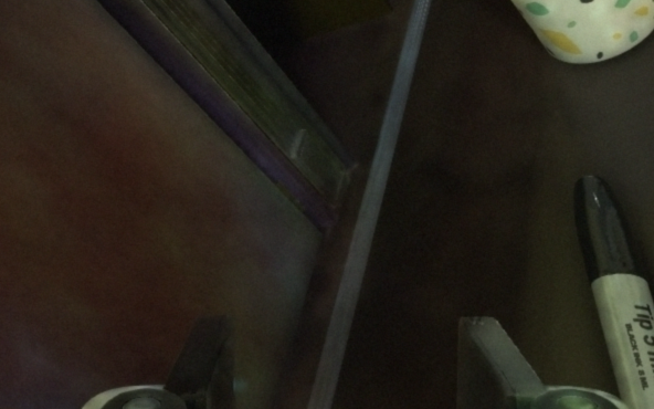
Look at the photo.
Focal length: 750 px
distance from the spot at pixel (325, 172) to the spot at pixel (421, 230), in centimetres?
6.0 cm
Farther one, the spot at pixel (280, 292) or the spot at pixel (339, 56)?
the spot at pixel (339, 56)
the depth at the spot at pixel (325, 172), in centimetres?
39.1 cm
Compare the depth of the spot at pixel (107, 315) and the spot at pixel (421, 230). Which is farther?
the spot at pixel (421, 230)
